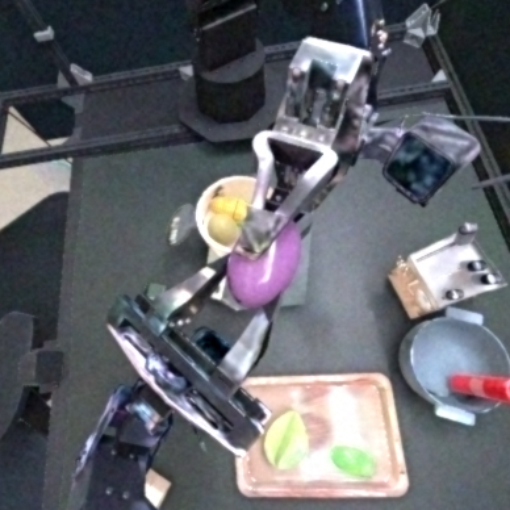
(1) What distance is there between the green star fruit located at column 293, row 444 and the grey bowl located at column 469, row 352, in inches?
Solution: 11.1 inches.
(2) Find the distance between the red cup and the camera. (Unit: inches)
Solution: 12.0 inches.
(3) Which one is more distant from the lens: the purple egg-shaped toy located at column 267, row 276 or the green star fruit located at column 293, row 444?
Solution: The green star fruit.
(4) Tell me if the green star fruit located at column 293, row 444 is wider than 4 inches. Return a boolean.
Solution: False
